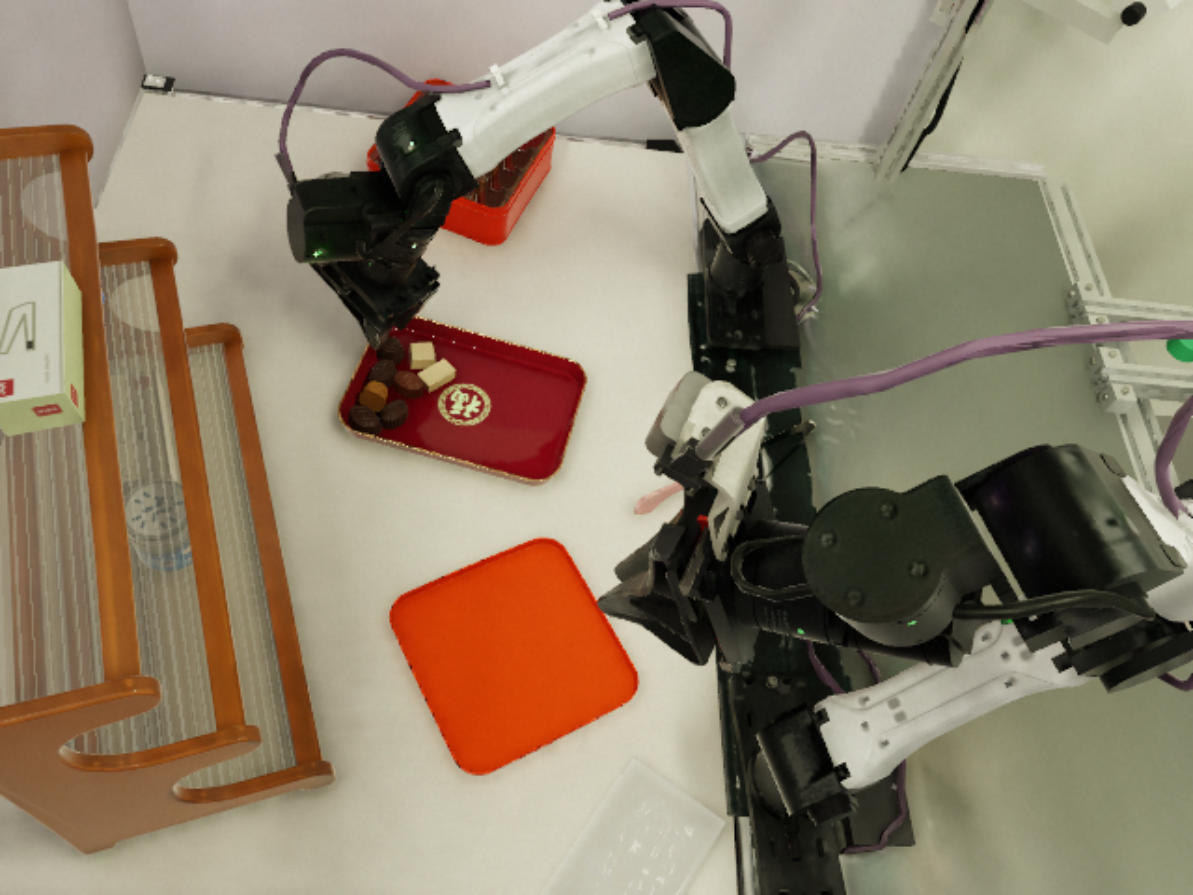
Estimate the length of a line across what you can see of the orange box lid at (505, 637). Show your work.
Physical size ~ 19.0 cm
Edge pixels: (469, 565), (557, 740)
Size in the image = sqrt((557 - 469)**2 + (740 - 565)**2) = 196 px
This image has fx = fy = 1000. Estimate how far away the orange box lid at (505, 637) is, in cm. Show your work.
Distance from the camera = focal length * physical size / size in the image = 1000 * 19.0 / 196 = 96.9 cm
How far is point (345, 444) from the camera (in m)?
1.042
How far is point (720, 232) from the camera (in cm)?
109.8
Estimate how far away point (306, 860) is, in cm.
82.3
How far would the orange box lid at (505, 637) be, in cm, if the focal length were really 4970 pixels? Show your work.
Distance from the camera = focal length * physical size / size in the image = 4970 * 19.0 / 196 = 481.8 cm
